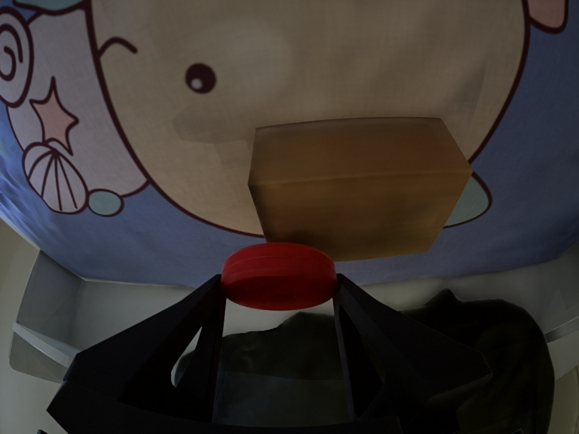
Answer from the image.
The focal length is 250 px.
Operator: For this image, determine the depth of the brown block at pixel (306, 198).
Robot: 0.091 m.
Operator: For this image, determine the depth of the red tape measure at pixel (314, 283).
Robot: 0.092 m.
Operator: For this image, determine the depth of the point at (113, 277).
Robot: 0.258 m.
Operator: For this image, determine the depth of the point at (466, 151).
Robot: 0.110 m.
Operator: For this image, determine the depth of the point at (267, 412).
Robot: 0.162 m.
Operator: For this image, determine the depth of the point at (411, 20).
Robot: 0.063 m.
